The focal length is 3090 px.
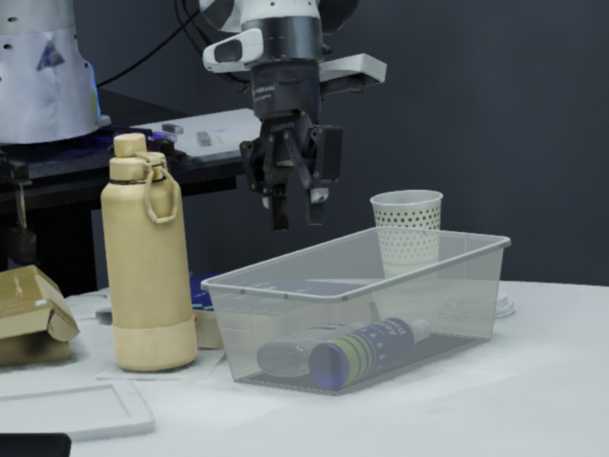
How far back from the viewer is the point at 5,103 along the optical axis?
13.072ft

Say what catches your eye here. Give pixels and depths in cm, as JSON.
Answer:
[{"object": "pale yellow drink bottle", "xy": [162, 289], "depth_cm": 343.7}, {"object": "clear plastic container", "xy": [363, 291], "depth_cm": 328.1}]

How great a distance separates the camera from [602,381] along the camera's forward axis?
3.288 meters

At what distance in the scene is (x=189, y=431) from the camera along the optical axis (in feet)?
10.500

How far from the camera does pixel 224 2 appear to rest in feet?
11.110

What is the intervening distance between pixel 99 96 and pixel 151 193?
1.183 metres

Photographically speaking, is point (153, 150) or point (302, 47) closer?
point (302, 47)

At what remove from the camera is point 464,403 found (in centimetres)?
324.0

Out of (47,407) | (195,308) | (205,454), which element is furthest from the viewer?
(195,308)

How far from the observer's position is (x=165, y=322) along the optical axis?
3.444 meters

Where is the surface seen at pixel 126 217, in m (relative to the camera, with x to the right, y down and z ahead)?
(-0.197, -0.012, 3.421)

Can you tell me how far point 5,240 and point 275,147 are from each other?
2.136 ft

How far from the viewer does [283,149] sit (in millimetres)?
3351

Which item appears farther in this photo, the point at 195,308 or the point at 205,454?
the point at 195,308

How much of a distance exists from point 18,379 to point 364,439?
523mm

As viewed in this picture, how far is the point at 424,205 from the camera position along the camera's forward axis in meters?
3.754

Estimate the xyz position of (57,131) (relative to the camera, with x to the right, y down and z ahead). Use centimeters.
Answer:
(-31.8, -12.5, 398.0)

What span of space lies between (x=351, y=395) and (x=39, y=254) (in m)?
0.801
